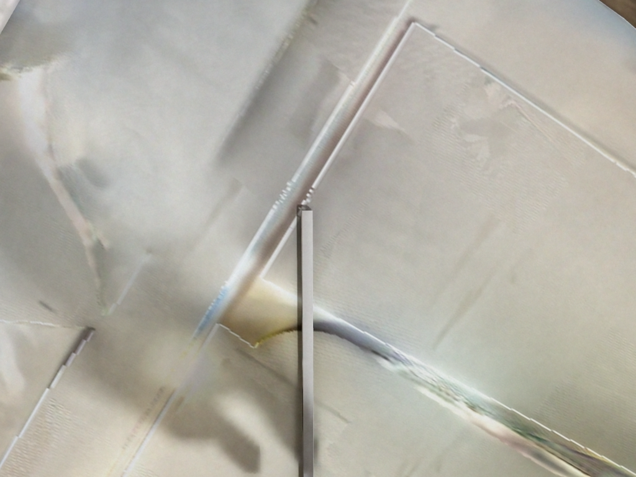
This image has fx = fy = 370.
Question: Estimate the camera's range to the spot at <305, 459>.
a: 12 cm
b: 18 cm
c: 28 cm
Answer: b: 18 cm

Question: distance from camera to the spot at <302, 417>?
a: 36 cm
b: 5 cm
c: 18 cm
d: 9 cm
Answer: c: 18 cm

Question: the depth at the spot at <302, 331>?
a: 18 cm
b: 9 cm
c: 4 cm
d: 35 cm
Answer: a: 18 cm

Question: Tell me how far into the scene the spot at <12, 11> sits, measured from the camera.
a: 3 cm
b: 16 cm
c: 5 cm
d: 9 cm
Answer: b: 16 cm

Question: Is the spot at <310, 243> less than 20 cm away from where the picture was taken?
a: Yes
b: No
Answer: a: Yes

Question: Please tell me the depth of the spot at <307, 287> as seen from the camera.
a: 59 cm
b: 32 cm
c: 17 cm
Answer: c: 17 cm

